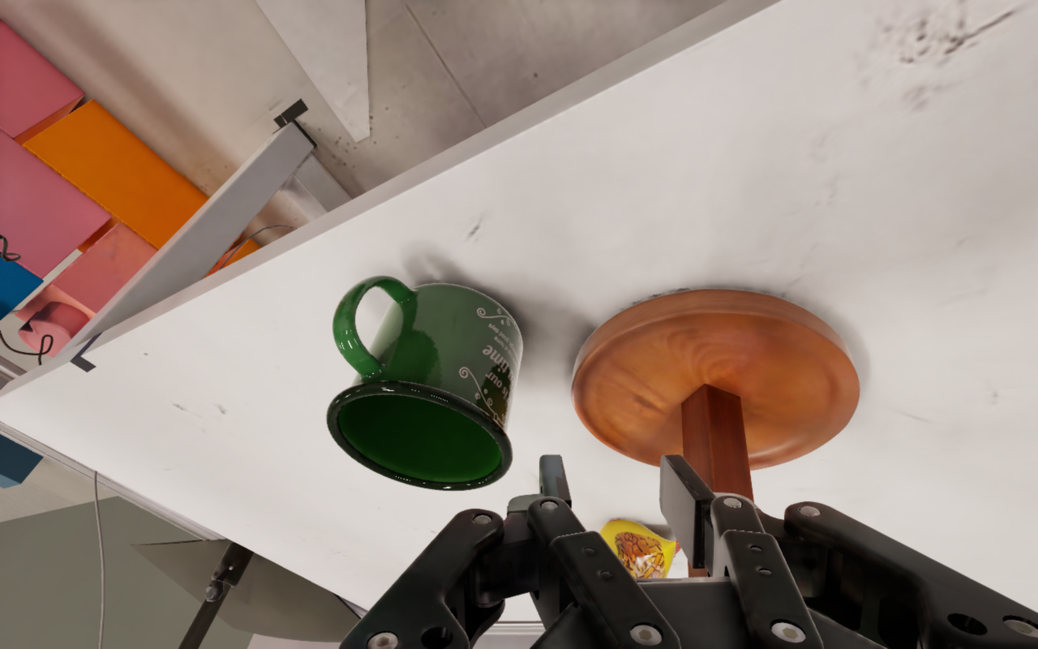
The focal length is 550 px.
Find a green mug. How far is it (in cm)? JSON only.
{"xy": [405, 423], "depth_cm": 31.1}
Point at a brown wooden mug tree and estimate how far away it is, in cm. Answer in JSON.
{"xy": [748, 414], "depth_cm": 30.3}
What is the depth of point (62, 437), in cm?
52.7
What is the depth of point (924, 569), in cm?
12.1
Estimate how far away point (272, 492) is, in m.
0.543
